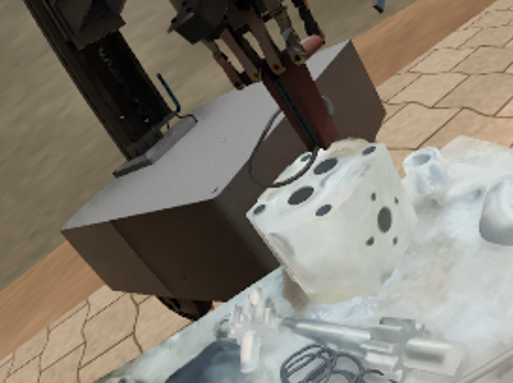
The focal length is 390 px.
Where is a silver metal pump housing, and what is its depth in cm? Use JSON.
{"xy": [327, 241], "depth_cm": 26.8}
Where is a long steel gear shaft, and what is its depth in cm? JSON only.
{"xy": [389, 357], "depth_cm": 21.0}
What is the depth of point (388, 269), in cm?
28.8
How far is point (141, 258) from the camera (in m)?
0.647
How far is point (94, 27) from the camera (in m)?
0.750
